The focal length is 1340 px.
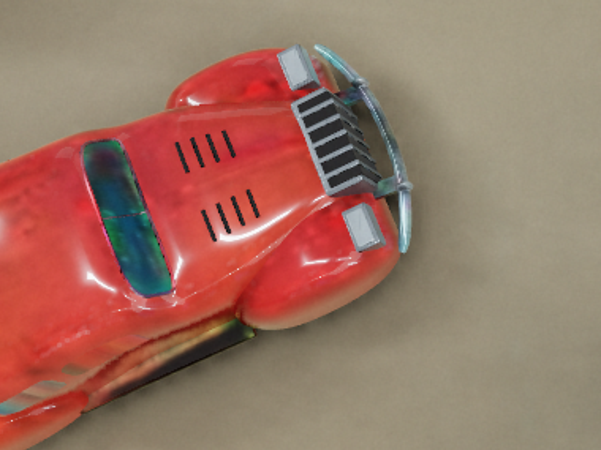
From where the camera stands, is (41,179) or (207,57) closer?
(41,179)

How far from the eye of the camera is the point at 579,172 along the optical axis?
24.2cm

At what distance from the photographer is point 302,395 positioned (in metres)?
0.253

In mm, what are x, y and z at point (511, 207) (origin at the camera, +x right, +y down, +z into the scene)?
(38, -3, 245)

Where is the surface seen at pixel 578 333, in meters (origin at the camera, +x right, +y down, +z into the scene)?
(0.049, 0.019, 0.238)

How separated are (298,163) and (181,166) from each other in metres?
0.020

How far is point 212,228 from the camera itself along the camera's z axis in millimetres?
231

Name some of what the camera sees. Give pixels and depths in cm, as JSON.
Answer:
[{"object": "red toy car", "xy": [236, 212], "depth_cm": 23.1}]

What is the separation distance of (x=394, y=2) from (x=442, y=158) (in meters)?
0.032

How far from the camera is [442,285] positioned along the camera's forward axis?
0.247 meters

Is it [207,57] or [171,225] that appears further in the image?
[207,57]

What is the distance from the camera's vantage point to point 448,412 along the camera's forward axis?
244mm

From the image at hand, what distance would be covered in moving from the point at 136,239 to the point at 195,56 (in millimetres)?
54

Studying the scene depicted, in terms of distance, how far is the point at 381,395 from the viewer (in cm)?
24.8

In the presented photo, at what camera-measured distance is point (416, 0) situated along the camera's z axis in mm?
256

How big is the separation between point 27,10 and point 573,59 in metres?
0.115

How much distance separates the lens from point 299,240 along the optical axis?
0.231m
